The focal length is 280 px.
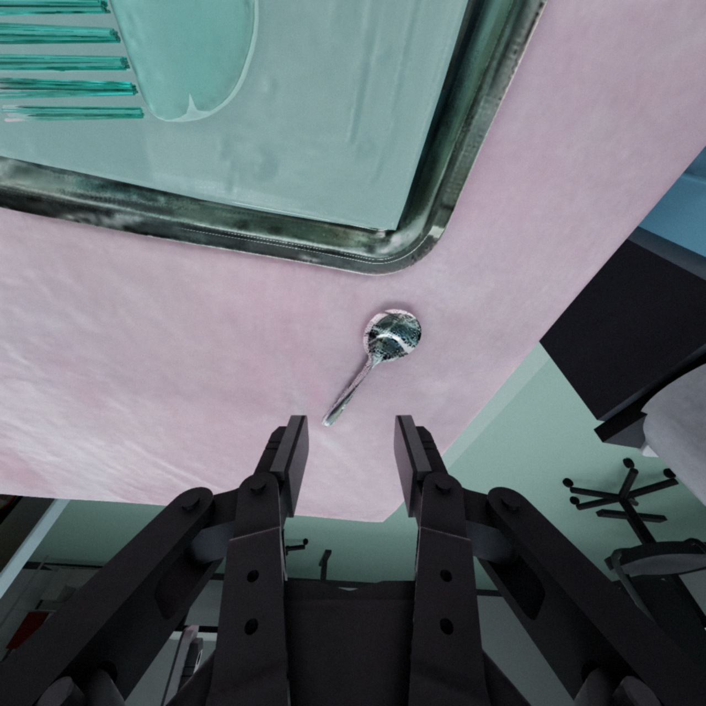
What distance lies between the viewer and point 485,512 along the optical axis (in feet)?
0.285

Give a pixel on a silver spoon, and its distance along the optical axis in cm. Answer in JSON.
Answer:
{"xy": [385, 344], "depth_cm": 22.0}

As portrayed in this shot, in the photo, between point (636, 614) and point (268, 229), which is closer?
point (636, 614)

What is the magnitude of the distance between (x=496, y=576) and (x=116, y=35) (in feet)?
0.763

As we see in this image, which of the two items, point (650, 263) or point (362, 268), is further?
point (650, 263)

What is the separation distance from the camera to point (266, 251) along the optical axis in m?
0.155

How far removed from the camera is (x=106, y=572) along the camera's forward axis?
0.218ft

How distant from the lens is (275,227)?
15.4 centimetres

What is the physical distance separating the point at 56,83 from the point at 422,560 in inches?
8.59

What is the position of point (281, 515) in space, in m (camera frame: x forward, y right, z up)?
(0.094, -0.024, -0.054)

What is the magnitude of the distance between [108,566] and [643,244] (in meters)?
0.451

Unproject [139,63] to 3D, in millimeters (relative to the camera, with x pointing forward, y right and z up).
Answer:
(112, -85, 115)

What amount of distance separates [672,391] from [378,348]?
0.248 m

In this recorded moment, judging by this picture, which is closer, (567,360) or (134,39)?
(134,39)

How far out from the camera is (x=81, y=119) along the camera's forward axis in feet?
0.408

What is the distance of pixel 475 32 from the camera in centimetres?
10.9

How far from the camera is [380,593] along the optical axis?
64mm

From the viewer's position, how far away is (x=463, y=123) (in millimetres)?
119
